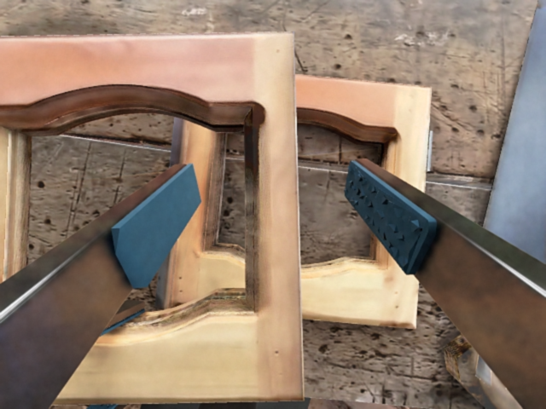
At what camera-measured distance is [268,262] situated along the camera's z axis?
0.154 meters

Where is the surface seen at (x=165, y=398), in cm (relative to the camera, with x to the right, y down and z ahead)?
(-8.0, 14.5, 15.0)

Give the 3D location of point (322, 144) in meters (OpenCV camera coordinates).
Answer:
(0.065, -0.080, 0.266)

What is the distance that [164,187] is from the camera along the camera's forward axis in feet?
0.221

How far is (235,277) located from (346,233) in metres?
0.151

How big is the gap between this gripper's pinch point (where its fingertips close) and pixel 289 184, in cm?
6.0

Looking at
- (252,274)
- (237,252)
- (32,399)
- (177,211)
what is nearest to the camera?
(32,399)

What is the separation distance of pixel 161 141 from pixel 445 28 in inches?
16.14

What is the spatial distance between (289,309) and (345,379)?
0.642ft

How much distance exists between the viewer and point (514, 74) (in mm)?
268

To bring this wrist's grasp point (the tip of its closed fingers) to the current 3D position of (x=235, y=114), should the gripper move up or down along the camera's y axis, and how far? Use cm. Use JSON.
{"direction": "up", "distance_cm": 6.2}

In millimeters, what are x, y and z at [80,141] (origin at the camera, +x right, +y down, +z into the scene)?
(-256, -84, 268)

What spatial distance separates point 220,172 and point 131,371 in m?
0.197

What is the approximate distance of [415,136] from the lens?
0.785 feet

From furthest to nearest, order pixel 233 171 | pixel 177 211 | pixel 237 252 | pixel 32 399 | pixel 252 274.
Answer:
pixel 233 171, pixel 237 252, pixel 252 274, pixel 177 211, pixel 32 399

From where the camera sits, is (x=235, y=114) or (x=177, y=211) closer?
(x=177, y=211)

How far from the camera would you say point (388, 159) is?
0.798 ft

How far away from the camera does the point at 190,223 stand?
0.776 feet

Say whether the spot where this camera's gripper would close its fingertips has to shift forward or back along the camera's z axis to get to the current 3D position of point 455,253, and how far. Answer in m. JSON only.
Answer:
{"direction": "back", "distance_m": 0.054}

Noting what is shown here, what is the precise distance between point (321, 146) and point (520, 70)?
0.926 ft

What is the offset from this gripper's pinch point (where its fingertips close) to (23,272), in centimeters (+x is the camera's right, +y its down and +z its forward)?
(-4.3, 2.3, -6.2)

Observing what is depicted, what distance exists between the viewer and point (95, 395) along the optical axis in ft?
0.493

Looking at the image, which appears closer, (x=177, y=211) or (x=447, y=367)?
(x=177, y=211)

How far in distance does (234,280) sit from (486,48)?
44.8 cm

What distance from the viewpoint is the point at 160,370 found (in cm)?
15.1

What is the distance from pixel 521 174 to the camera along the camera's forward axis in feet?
0.847

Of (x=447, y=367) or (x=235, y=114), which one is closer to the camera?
(x=235, y=114)
